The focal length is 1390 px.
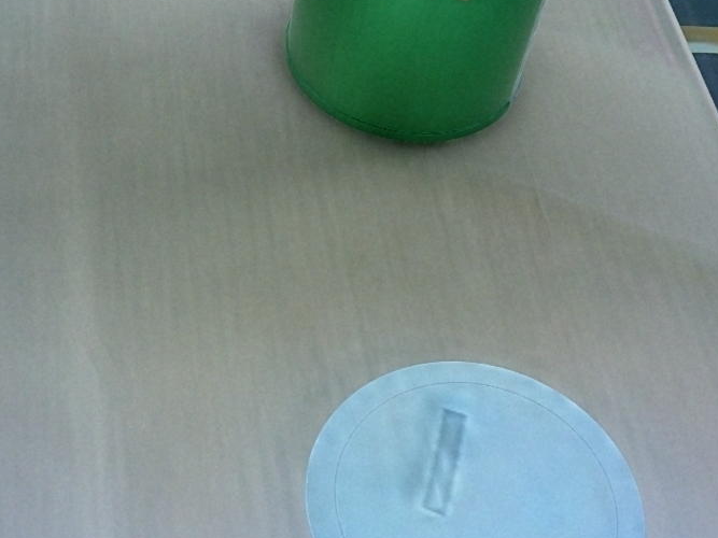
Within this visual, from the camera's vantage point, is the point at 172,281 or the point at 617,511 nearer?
the point at 617,511

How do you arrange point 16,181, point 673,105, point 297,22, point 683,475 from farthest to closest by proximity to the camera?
1. point 673,105
2. point 297,22
3. point 16,181
4. point 683,475

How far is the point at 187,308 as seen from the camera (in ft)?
1.041

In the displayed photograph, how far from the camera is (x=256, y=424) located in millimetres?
300

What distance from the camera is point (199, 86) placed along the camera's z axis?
1.195 feet

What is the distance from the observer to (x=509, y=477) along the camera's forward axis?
0.299 m

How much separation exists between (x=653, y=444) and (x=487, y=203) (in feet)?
0.252

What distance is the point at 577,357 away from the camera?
324 mm

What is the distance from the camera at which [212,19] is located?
38.2 cm

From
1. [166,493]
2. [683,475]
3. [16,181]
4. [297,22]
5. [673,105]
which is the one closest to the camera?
[166,493]

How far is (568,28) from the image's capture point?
40.1cm

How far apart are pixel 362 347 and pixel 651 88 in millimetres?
128

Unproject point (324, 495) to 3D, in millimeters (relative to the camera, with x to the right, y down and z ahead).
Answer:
(-7, 47, 290)

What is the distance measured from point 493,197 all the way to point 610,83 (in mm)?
60

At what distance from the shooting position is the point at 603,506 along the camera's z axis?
11.72 inches

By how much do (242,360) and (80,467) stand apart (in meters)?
0.044

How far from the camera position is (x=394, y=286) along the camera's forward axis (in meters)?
0.330

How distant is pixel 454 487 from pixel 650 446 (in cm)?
4.8

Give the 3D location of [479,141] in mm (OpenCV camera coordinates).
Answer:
(32, -33, 366)

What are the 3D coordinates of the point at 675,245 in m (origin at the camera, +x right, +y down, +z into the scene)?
(0.080, -0.006, 0.351)

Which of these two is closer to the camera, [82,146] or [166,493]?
[166,493]

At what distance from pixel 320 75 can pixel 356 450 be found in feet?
0.353

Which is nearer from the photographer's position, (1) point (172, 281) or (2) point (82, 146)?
(1) point (172, 281)
